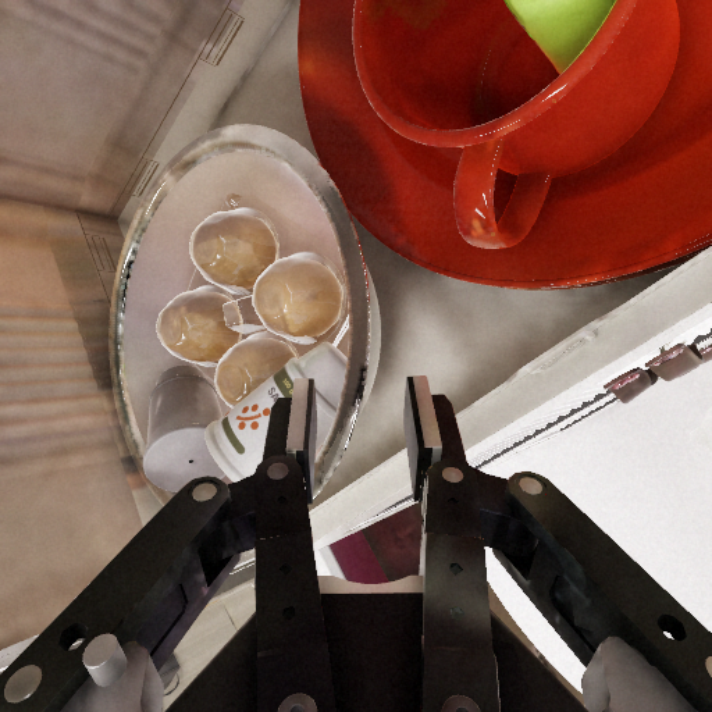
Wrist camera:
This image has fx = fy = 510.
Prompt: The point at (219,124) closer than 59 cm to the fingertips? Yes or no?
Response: Yes.

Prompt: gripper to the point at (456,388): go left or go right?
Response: Right.

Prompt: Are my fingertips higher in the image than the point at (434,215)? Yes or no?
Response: No.

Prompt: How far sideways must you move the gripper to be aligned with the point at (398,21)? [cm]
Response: Right: 1.3 cm.

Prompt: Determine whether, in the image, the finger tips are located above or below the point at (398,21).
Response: Below.

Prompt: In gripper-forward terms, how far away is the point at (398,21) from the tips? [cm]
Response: About 7.7 cm.

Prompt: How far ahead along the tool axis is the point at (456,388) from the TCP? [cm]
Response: About 6.3 cm.

